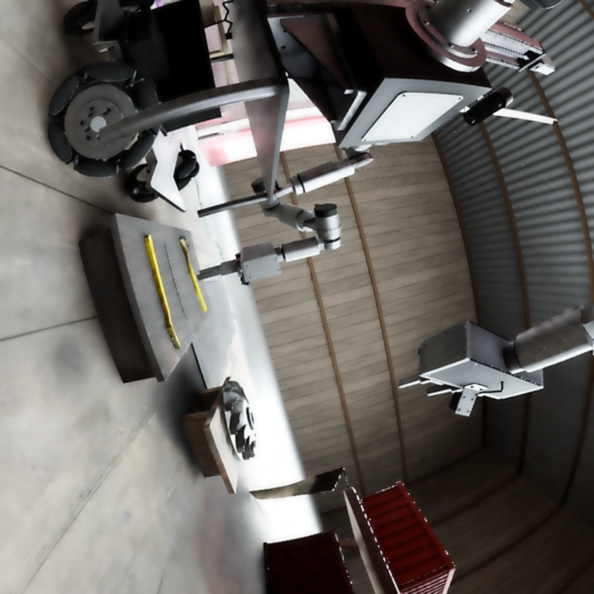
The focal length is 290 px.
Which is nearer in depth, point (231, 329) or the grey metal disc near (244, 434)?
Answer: The grey metal disc near (244, 434) is closer to the camera.
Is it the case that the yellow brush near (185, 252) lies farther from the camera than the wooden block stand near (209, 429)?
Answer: Yes
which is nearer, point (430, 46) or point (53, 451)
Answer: Closer: point (53, 451)
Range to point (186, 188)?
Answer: The camera is 122.9 centimetres from point (186, 188).
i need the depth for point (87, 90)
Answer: I'd say 23.8 centimetres.
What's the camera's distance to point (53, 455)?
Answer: 19.2 centimetres, roughly.
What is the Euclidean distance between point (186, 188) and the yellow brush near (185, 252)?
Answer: Around 76.1 centimetres.
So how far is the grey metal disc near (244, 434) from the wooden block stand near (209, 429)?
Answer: About 12.6 centimetres apart.
